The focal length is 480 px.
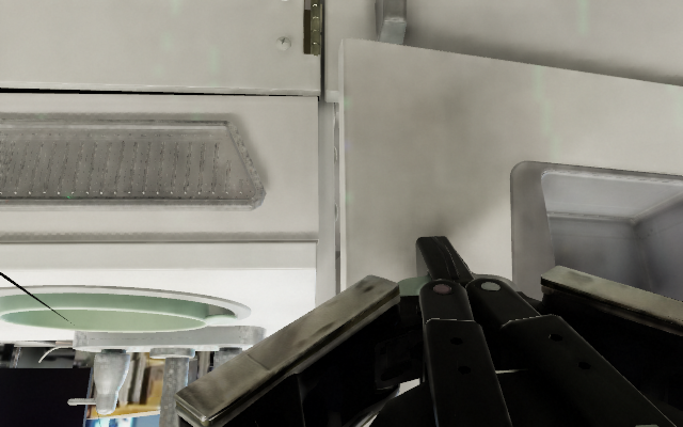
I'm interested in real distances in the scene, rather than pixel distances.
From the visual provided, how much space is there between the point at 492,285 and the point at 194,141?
159 millimetres

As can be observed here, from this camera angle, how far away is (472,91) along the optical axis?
20.9cm

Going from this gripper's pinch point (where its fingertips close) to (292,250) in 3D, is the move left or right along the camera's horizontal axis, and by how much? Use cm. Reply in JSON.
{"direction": "left", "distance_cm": 5.3}

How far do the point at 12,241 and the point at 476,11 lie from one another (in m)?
0.256

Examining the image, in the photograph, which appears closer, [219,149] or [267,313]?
[219,149]

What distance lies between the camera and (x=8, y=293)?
23.8 centimetres

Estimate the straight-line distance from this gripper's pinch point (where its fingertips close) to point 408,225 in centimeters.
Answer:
1.7

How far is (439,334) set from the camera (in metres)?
0.097

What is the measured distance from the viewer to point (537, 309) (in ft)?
0.402

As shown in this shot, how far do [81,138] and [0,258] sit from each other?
63mm

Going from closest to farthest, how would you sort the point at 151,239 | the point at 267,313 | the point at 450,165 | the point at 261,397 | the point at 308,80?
1. the point at 261,397
2. the point at 450,165
3. the point at 151,239
4. the point at 308,80
5. the point at 267,313

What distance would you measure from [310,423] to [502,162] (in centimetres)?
13.9

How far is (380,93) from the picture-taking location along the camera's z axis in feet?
0.648

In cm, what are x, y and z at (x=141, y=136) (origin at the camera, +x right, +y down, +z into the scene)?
(-9.4, -3.6, 22.8)

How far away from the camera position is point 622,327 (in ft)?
0.355

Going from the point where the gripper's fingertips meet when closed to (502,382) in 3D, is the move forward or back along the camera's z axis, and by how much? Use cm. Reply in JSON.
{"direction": "back", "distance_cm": 7.7}

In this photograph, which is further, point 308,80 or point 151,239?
point 308,80

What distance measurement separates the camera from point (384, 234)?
6.98 inches

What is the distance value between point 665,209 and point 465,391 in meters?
0.209

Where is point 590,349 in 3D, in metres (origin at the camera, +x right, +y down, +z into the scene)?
(0.047, 0.025, 0.091)

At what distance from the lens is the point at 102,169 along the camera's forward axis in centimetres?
22.2

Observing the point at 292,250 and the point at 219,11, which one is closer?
the point at 292,250

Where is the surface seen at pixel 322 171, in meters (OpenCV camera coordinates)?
(-0.009, -0.021, 0.240)

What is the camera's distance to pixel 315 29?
0.839ft

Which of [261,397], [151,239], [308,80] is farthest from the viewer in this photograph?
[308,80]

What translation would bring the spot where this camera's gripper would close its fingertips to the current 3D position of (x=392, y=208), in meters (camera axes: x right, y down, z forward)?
(-0.013, -0.018, 0.010)

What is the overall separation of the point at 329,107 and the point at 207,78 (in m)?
0.062
